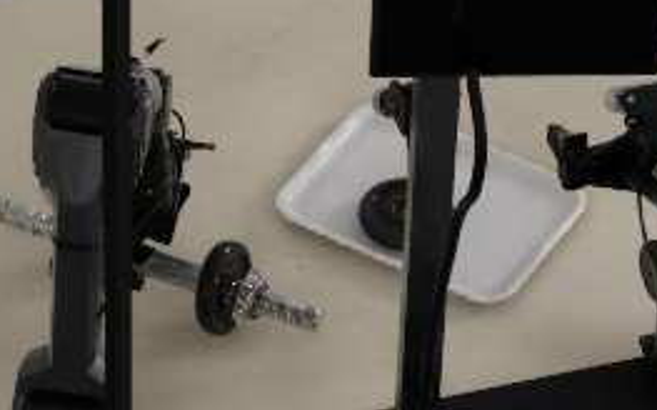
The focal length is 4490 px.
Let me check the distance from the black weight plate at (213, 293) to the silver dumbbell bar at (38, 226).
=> about 0.20 m
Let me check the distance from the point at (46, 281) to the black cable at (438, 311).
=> about 0.56 m
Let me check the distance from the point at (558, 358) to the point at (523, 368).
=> about 0.04 m
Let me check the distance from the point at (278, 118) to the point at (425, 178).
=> about 0.69 m
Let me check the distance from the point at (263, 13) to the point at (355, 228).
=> about 0.34 m
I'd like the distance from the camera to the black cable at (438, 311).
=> about 3.89 m
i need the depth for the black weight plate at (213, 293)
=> about 4.21 m
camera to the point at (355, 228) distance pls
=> about 4.38 m
